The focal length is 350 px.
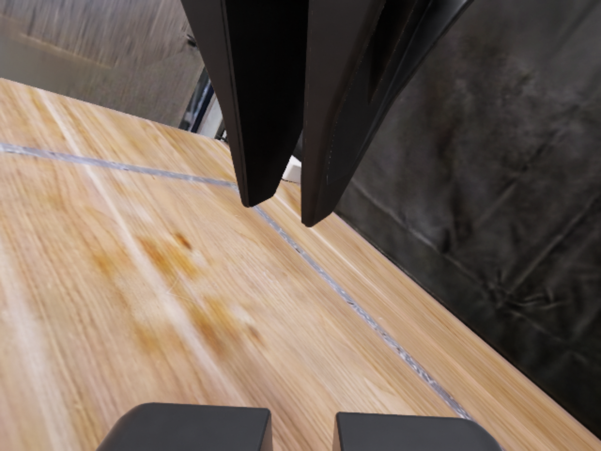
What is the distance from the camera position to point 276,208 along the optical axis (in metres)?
0.632

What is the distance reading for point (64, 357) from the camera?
0.710 ft

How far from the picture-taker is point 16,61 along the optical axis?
143.2cm

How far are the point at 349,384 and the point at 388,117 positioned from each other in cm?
55.5

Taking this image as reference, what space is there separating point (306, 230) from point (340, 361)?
0.292 m

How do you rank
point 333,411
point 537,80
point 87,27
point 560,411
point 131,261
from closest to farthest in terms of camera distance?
point 333,411 < point 131,261 < point 560,411 < point 537,80 < point 87,27

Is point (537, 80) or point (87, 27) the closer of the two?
point (537, 80)

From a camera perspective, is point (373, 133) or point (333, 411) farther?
point (333, 411)

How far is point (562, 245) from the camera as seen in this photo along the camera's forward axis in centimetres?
54.7

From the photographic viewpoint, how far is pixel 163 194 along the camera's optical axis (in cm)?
45.5

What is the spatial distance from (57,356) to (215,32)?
0.225 metres

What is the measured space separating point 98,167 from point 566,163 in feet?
2.260

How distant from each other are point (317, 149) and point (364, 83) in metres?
0.023

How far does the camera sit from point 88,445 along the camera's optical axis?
0.606 ft

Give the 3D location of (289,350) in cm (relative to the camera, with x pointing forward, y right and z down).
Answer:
(32.9, -1.0, 11.9)

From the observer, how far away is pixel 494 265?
23.65 inches

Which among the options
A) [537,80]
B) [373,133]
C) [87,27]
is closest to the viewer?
[373,133]

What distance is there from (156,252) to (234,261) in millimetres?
91

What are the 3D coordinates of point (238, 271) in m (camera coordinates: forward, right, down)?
(0.397, -0.072, 0.052)

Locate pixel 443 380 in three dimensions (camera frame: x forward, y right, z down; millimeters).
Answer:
(431, 178, 192)

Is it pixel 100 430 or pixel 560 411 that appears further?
pixel 560 411

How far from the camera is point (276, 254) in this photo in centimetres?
48.1

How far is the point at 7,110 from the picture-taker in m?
0.430
